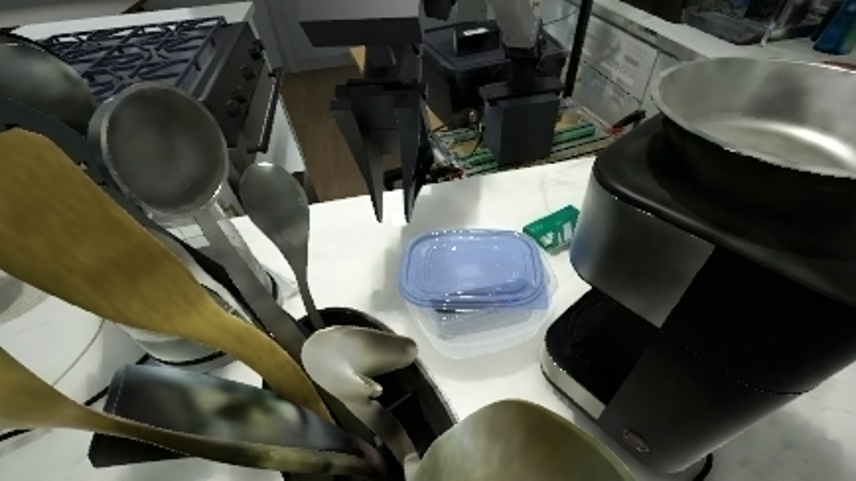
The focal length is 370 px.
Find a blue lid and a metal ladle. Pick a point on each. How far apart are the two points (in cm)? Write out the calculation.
Blue lid: at (472, 269), depth ≈ 41.0 cm
Metal ladle: at (178, 148), depth ≈ 23.1 cm
Gap across the image ≈ 21.0 cm
Depth gap = 41.0 − 23.1 = 17.9 cm
Total distance = √(gap across the image² + depth gap²) = √(21.0² + 17.9²) = 27.6 cm
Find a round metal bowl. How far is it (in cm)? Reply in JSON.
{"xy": [722, 115], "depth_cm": 24.3}
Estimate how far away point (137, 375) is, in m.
0.19
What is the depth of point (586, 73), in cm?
154.9
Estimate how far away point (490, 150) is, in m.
1.01
